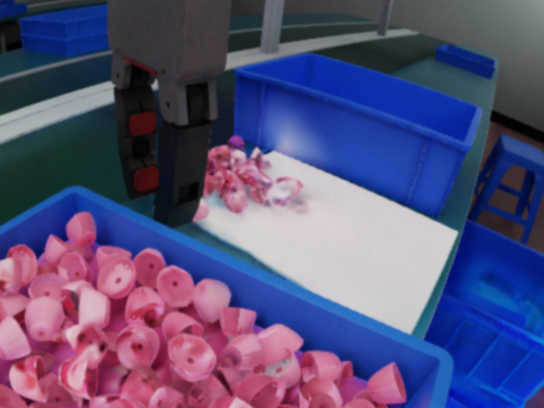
The spot at pixel <424, 99> or the crate at <351, 112>, farther from camera? -> the spot at pixel <424, 99>
The spot at pixel <73, 296> or the spot at pixel <174, 261>, farther from camera? -> the spot at pixel <174, 261>
The spot at pixel <59, 127> or the spot at pixel <181, 379>, farther from camera? -> the spot at pixel <59, 127>
The spot at pixel <430, 280> or the spot at pixel <172, 80>, farther from camera? -> the spot at pixel <430, 280>
